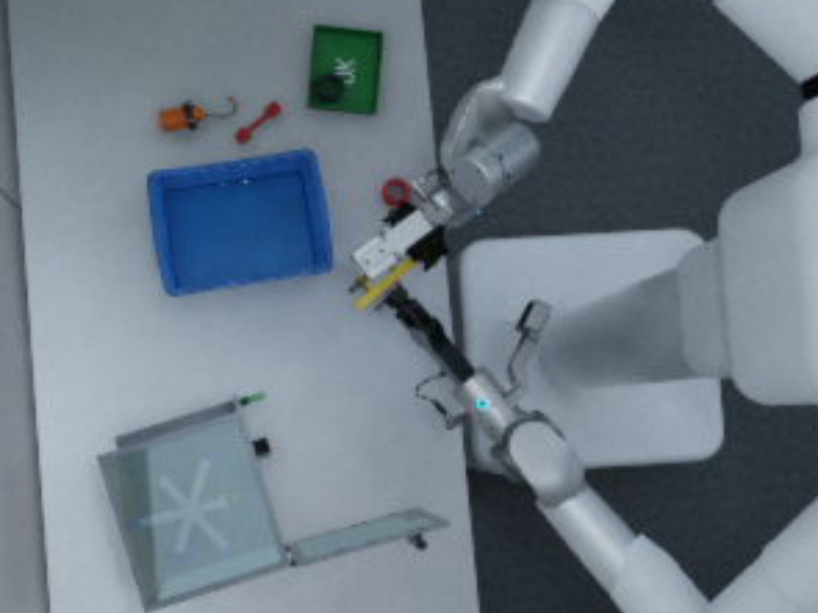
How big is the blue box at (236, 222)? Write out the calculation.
True span: about 24.8 cm
Opposite edges: (152, 235), (327, 209)
Apparent span = sqrt((327 - 152)^2 + (235 - 209)^2) = 177 px
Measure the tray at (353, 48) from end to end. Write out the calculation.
True span: about 12.9 cm
Opposite edges: (341, 112), (349, 28)
Apparent span = sqrt((349 - 341)^2 + (112 - 28)^2) = 84 px
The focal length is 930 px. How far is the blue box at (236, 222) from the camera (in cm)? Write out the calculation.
Distance from the camera = focal length * true span / apparent span = 930 * 24.8 / 177 = 130.3 cm
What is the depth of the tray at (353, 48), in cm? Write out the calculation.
Distance from the camera = focal length * true span / apparent span = 930 * 12.9 / 84 = 142.8 cm
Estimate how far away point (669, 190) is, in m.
2.18
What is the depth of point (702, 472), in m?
2.14
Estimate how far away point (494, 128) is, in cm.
102.8
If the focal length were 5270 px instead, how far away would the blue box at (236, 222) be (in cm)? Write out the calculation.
Distance from the camera = focal length * true span / apparent span = 5270 * 24.8 / 177 = 738.4 cm
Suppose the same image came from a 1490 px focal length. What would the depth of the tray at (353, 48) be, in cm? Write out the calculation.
Distance from the camera = focal length * true span / apparent span = 1490 * 12.9 / 84 = 228.8 cm
